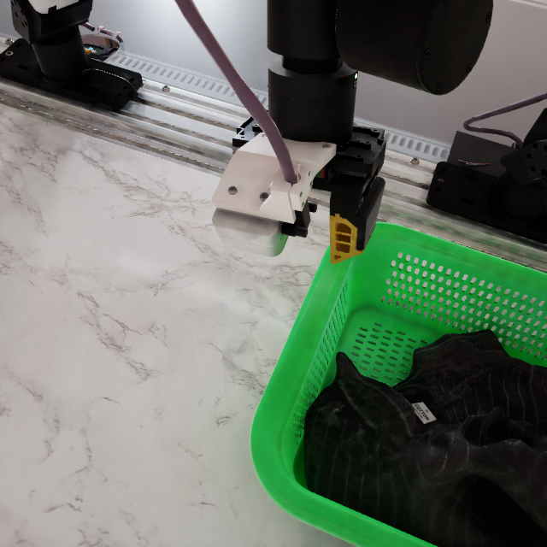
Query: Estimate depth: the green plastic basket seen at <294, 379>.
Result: 40 cm
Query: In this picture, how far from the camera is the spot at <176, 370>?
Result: 51 cm
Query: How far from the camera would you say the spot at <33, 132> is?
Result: 68 cm
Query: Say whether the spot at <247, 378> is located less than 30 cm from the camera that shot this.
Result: no
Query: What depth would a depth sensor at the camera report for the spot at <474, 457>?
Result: 36 cm
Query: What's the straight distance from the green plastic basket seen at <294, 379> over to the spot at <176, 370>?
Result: 15 cm
